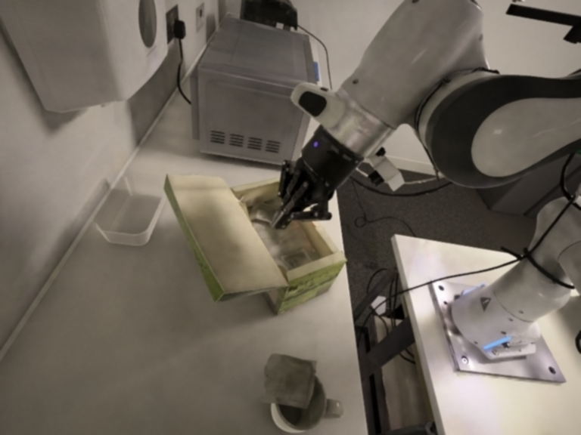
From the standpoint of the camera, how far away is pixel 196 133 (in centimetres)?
79.8

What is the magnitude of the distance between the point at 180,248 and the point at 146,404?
288 millimetres

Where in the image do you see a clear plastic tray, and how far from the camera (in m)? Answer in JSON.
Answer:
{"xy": [138, 195], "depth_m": 0.694}

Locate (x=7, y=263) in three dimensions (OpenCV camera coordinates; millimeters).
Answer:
(-416, 68, 424)

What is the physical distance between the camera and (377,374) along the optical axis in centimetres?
122.6

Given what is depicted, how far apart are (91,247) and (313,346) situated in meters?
0.481

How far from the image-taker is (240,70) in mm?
676

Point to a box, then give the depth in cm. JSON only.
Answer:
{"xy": [240, 266], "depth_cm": 45.8}

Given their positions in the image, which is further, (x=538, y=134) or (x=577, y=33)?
(x=577, y=33)

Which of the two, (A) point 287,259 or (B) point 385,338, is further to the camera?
(B) point 385,338

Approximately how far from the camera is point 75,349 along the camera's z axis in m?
0.460

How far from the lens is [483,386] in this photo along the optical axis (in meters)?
0.706

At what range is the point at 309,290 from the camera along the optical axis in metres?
0.547

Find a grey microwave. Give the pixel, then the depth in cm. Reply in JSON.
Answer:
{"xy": [256, 96], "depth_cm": 69.6}

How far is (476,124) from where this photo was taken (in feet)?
0.787

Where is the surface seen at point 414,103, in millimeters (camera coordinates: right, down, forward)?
(140, -130, 326)

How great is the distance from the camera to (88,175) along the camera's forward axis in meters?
0.596

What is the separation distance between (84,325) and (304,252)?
0.409m

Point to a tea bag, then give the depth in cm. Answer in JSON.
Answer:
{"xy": [289, 389], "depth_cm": 38.5}

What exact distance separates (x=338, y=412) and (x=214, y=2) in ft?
5.818

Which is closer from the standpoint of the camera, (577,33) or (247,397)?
(247,397)
